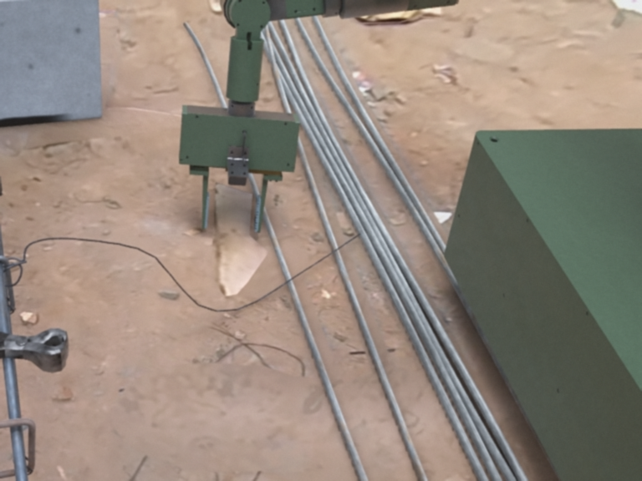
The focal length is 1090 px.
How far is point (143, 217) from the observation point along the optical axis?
150.6 cm

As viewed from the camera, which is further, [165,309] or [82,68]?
[82,68]

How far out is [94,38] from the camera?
1.630m

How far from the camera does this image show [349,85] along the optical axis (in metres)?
1.869

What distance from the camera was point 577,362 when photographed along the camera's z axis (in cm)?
110.2

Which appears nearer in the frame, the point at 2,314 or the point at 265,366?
the point at 2,314

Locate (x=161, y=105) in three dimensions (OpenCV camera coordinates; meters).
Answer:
(-0.258, -0.219, 1.760)

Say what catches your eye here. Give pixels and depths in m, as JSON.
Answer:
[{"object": "grey rebar cage", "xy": [12, 397], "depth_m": 0.865}, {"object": "flat beige scrap", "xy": [228, 233], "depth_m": 1.498}, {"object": "thin dark grey wire", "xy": [15, 264], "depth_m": 0.994}, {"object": "loose rebar bar", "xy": [395, 407], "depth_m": 1.266}]

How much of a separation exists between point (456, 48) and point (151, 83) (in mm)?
605

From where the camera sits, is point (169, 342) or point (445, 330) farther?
point (445, 330)

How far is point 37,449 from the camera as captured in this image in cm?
115.9

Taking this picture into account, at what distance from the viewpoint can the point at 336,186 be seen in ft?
5.311

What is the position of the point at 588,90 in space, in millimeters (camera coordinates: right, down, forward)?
(492, -276, 2002)

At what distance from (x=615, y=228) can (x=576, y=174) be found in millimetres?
104

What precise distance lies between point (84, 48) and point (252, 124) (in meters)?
0.363

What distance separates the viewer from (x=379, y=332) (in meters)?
1.383

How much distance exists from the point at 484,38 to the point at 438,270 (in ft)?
2.515

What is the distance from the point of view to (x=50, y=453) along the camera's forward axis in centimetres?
115.8
